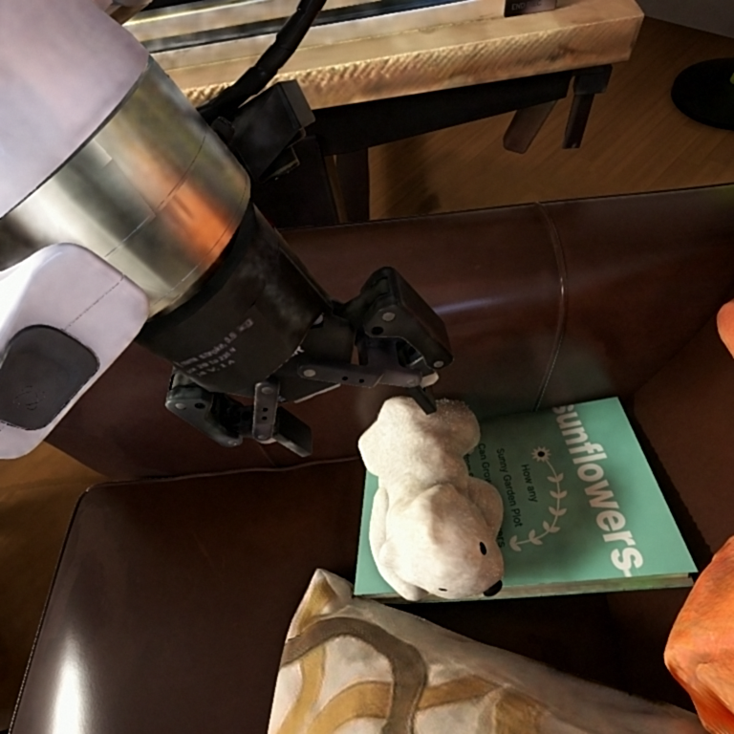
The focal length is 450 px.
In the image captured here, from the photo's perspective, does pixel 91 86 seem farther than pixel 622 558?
No

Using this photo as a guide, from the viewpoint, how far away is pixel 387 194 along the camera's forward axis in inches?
53.08

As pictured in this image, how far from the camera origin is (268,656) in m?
0.36

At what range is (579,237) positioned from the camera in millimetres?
334

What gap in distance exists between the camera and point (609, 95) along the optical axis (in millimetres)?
1430

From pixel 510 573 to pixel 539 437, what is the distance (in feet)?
0.41

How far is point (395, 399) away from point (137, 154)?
0.28 meters

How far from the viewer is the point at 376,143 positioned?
16.59 inches

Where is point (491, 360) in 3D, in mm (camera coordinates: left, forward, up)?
(-100, 361, 5)

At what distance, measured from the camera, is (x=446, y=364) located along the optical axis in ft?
0.77

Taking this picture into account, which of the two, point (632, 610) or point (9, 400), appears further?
point (632, 610)

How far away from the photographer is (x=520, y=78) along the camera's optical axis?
1.222 feet

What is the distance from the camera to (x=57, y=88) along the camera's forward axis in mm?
109

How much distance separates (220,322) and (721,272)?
346mm

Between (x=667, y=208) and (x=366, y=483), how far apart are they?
13.24 inches

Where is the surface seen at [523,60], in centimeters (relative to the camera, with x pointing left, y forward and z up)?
(-12.0, 34.7, 23.6)

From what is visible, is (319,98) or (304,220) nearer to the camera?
(319,98)

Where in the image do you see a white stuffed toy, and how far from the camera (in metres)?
(453,540), 0.281 metres
